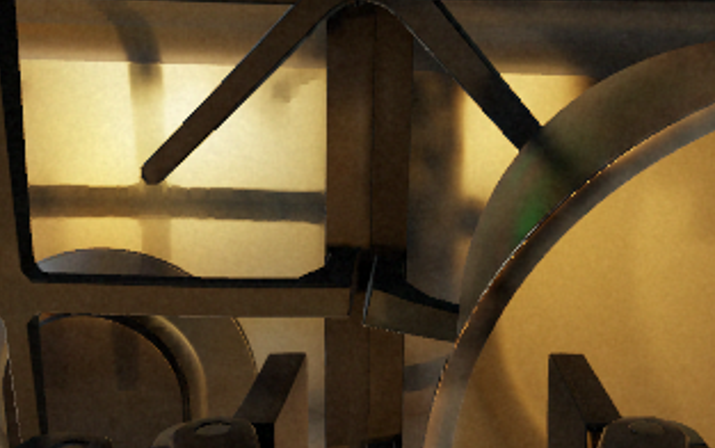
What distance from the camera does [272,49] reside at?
0.239 metres

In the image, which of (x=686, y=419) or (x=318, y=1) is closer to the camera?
(x=318, y=1)

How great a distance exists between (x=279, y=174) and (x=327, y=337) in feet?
0.227

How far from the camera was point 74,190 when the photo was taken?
338mm

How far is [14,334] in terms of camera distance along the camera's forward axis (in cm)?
27.5

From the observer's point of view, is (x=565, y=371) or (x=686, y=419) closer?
(x=565, y=371)

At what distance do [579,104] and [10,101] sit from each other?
16.4cm

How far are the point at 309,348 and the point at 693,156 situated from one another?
18.0 cm

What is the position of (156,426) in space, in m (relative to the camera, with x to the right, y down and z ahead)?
(-0.078, 0.079, 0.341)

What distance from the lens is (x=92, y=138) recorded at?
331mm

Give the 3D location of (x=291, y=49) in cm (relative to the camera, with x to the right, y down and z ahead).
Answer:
(-1.9, -5.0, 23.9)

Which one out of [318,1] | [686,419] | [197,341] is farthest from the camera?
[197,341]

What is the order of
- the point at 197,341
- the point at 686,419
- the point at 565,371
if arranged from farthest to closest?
the point at 197,341, the point at 686,419, the point at 565,371

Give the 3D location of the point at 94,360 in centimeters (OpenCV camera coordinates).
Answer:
(-10.0, 5.2, 33.4)

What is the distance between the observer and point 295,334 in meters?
0.351

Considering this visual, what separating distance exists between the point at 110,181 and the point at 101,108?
29 millimetres

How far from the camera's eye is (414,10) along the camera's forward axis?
234 millimetres

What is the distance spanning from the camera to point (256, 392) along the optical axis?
0.145 m

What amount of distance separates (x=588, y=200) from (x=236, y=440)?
0.066m

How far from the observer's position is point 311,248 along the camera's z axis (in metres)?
0.338

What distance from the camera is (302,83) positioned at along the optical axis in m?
0.317

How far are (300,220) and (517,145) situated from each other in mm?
117
